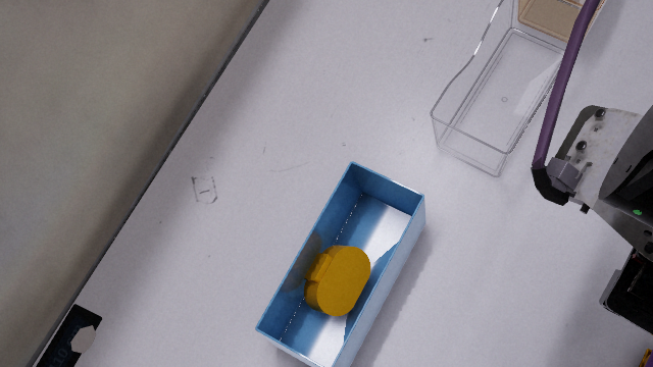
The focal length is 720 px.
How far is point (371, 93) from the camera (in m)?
0.726
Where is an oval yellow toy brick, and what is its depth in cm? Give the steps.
Position in the image: (327, 274)
Edge pixels: (318, 311), (353, 246)
Apparent size = √((353 − 318)² + (311 − 246)²) = 74 px
True size ≈ 6.3 cm
Depth = focal length × true size ÷ apparent size = 720 × 6.3 ÷ 74 = 61.3 cm
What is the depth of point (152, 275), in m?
0.691
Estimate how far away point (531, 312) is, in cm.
63.0
